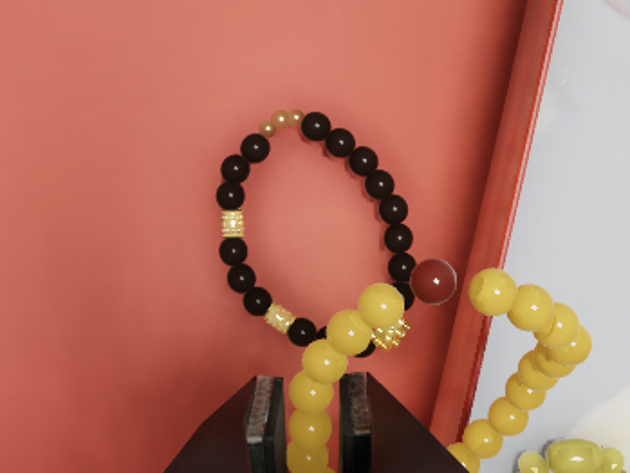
what is distance of the black bead bracelet near <230, 250> to the camera About 25.1 centimetres
How far off is the yellow bead bracelet near <560, 356> from the black bead bracelet near <230, 250>? About 11.2 centimetres
what depth is the spot at pixel <123, 221> at About 26.2 centimetres
